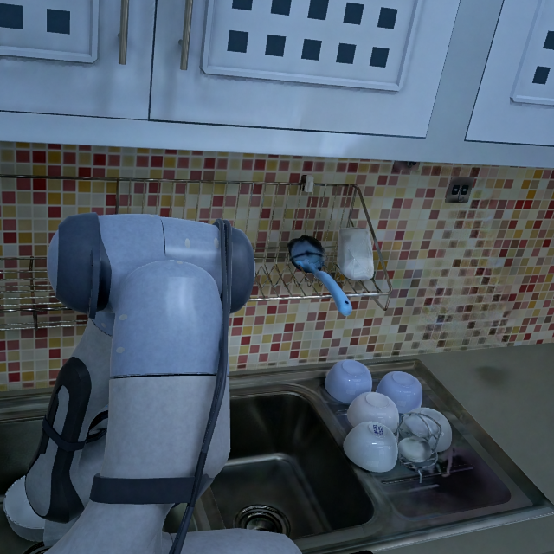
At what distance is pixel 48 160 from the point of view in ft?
3.739

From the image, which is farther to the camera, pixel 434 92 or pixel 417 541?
pixel 417 541

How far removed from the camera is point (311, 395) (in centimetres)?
146.8

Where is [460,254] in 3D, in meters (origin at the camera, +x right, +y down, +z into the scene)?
(0.433, -0.052, 1.571)

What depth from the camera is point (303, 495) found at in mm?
1438

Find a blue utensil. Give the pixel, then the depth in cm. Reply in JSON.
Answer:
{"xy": [310, 248], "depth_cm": 128.7}

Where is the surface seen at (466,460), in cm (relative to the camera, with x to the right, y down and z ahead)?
(38.6, 37.4, 135.7)

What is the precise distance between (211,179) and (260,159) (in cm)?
10.3

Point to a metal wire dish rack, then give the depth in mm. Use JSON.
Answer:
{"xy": [305, 183], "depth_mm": 1326}

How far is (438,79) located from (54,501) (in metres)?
0.779

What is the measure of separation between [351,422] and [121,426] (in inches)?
35.50

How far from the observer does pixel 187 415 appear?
56.4cm

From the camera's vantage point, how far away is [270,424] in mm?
1484

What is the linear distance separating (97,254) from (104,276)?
0.89 inches

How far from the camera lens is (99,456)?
91.5 centimetres

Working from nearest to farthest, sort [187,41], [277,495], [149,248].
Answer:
[149,248] → [187,41] → [277,495]

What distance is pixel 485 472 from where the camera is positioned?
4.370 ft

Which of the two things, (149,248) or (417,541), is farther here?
(417,541)

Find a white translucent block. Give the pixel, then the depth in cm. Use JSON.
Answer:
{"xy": [350, 259], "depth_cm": 125.7}

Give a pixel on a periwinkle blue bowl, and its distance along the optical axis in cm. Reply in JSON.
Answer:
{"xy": [340, 386], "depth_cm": 146.0}

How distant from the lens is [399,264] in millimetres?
1520

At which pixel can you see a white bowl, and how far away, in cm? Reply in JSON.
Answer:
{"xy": [373, 446], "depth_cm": 126.9}
